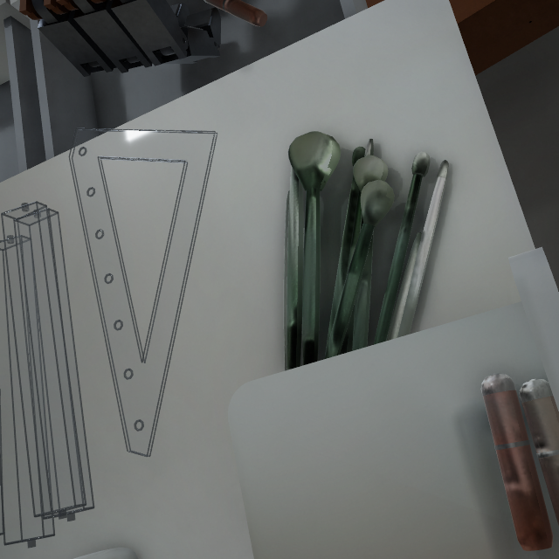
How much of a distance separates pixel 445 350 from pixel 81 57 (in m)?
0.426

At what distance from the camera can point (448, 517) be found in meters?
0.311

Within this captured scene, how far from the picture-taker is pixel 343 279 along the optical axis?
0.459 m

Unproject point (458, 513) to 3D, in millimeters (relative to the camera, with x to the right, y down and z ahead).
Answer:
(82, 107, 309)

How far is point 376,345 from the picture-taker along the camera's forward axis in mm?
341

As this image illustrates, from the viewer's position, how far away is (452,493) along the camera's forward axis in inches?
12.28

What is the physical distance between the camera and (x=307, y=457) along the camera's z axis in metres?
0.344

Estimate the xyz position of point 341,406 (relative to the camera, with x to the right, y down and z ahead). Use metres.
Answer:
(0.032, 0.064, 0.342)

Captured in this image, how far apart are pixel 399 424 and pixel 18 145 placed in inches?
19.92

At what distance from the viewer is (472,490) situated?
0.309 m

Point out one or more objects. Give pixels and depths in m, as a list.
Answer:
- green utensil [314, 167]: 0.468 m
- clear triangular panel [137, 415]: 0.509 m
- clear long bar [58, 437]: 0.522 m

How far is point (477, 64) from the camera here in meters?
1.031

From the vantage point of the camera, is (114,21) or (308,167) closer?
(308,167)

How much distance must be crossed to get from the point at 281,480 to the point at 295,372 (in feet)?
0.183

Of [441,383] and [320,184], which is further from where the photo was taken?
[320,184]

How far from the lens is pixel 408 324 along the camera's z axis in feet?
1.427

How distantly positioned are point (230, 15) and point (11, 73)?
232mm
